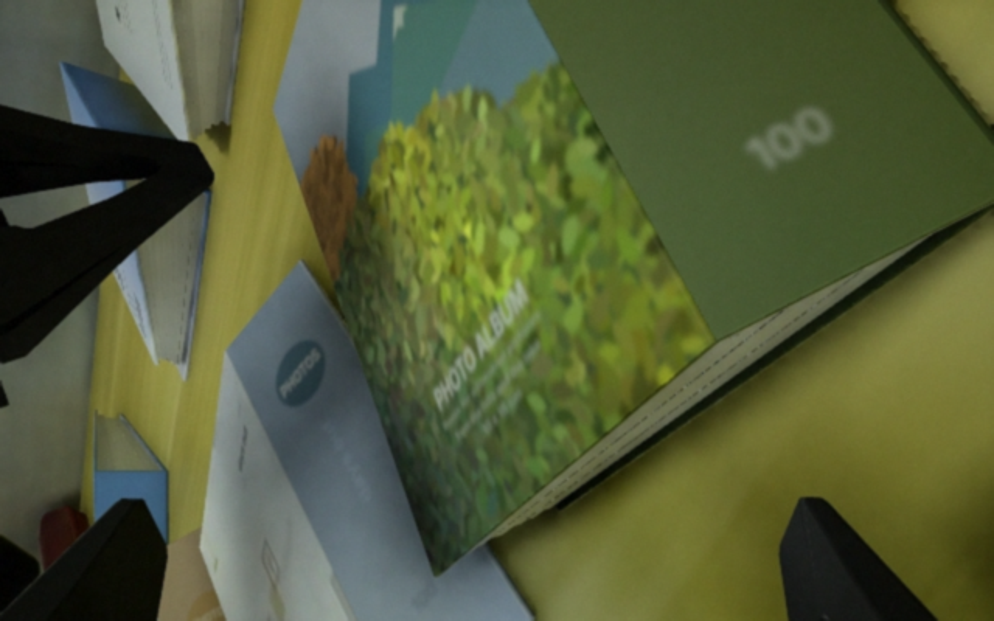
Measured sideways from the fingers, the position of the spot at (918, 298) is 0.075 meters right.
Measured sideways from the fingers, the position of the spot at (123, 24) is 0.199 meters left.
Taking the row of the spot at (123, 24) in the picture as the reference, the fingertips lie below it.
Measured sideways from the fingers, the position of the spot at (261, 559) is 0.091 meters left.
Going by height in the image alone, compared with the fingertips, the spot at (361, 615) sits lower.
